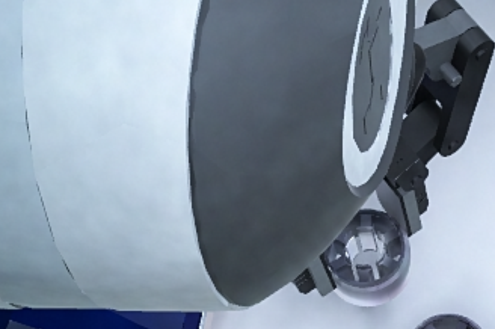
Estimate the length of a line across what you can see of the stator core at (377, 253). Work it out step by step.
Real size ~ 3.8 cm
Endpoints: (341, 297), (400, 226)
Size in pixels = sqrt((400 - 341)**2 + (297 - 226)**2) = 92 px
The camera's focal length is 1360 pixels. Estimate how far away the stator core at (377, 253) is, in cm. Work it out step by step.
Distance from the camera = focal length * real size / size in pixels = 1360 * 3.8 / 92 = 56.2 cm
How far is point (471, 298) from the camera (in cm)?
58.9
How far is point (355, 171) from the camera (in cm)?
25.8
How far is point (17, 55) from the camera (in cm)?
21.9
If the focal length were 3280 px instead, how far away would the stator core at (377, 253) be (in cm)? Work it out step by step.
Distance from the camera = focal length * real size / size in pixels = 3280 * 3.8 / 92 = 135.5 cm
